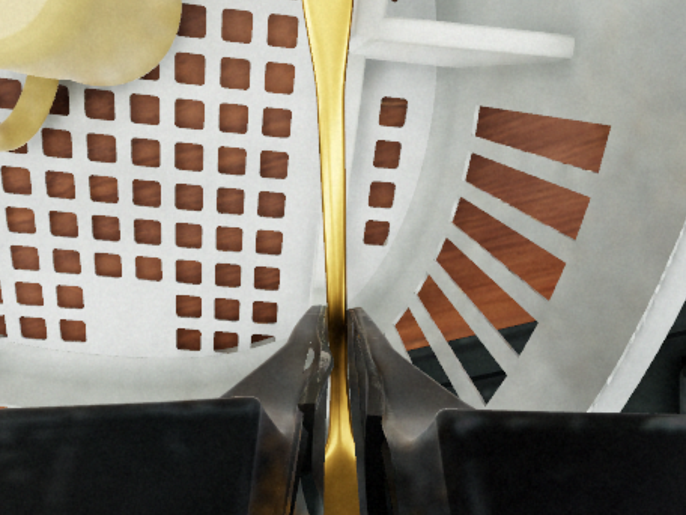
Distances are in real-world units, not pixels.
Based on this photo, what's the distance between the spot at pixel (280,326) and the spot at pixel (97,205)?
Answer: about 12.1cm
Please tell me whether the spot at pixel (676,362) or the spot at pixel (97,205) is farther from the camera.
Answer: the spot at pixel (676,362)
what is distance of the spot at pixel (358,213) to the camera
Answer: about 28.3cm
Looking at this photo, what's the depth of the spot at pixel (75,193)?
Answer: about 26.8cm
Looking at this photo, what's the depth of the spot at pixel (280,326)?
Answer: about 30.3cm
